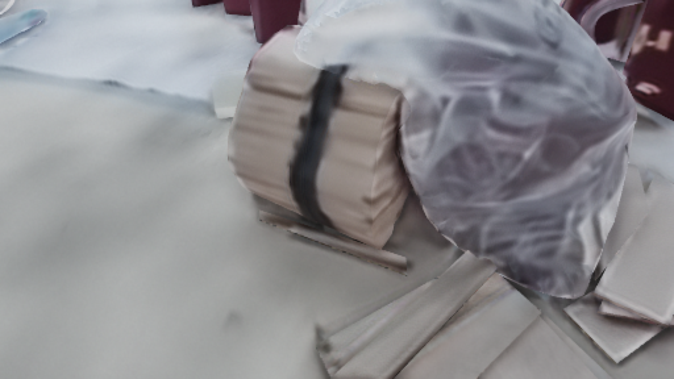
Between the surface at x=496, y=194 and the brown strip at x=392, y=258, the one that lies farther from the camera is the brown strip at x=392, y=258.
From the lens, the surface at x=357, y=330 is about 39.2 centimetres away.
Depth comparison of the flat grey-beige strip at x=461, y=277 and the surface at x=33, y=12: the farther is the surface at x=33, y=12.
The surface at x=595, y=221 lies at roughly 39.2 centimetres from the camera.
